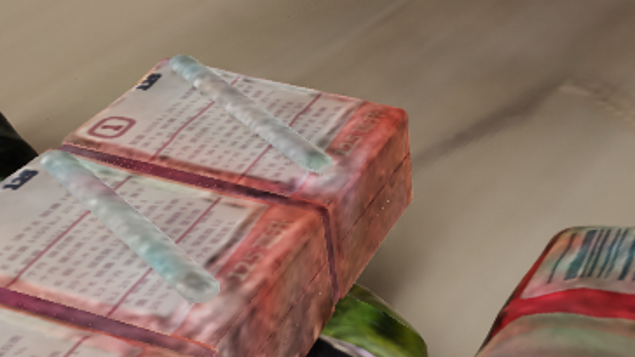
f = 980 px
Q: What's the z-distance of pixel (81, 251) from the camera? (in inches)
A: 9.0 inches
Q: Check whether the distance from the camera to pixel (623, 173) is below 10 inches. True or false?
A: False
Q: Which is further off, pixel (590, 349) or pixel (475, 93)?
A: Pixel (475, 93)
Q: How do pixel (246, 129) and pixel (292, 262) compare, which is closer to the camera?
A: Pixel (292, 262)
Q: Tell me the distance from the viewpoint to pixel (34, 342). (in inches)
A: 8.1 inches
